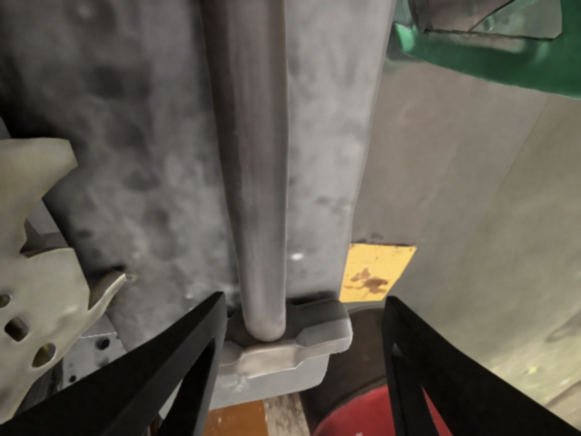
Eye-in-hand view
Question: What depth does the camera see the spot at pixel (364, 325) at?
Answer: ~126.8 cm.

Question: How long would a straight line from the green plastic stool seen at (491, 58) to the sledgehammer seen at (232, 53) be?
Answer: ~49.5 cm.

Question: Find the distance between the sledgehammer seen at (232, 53) and the camera.
Answer: ~12.0 cm.

